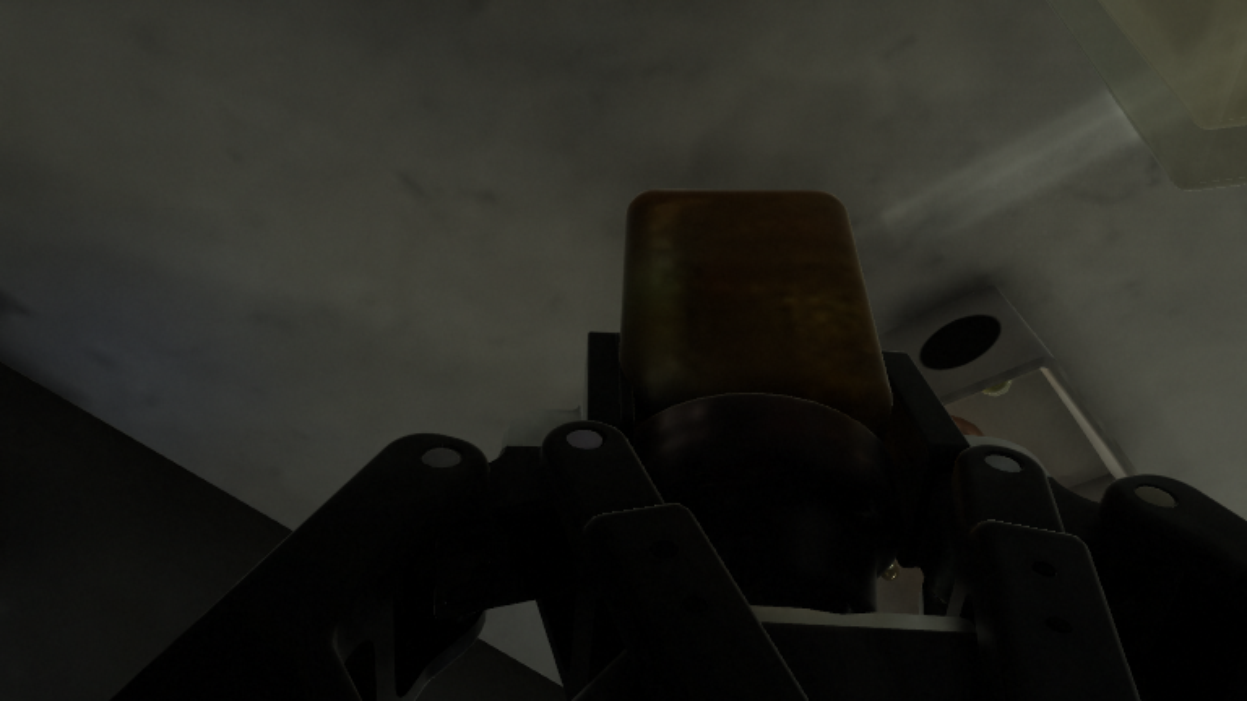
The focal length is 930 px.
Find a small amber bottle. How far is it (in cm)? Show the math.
Position in the image: (794, 275)
Endpoints: (622, 306), (873, 317)
Size in the image = sqrt((873 - 622)**2 + (317 - 306)**2) = 251 px
True size ~ 4.2 cm
Depth = focal length * true size / size in the image = 930 * 4.2 / 251 = 15.6 cm
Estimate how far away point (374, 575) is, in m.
0.097
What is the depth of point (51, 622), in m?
0.262
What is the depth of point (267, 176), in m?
0.213
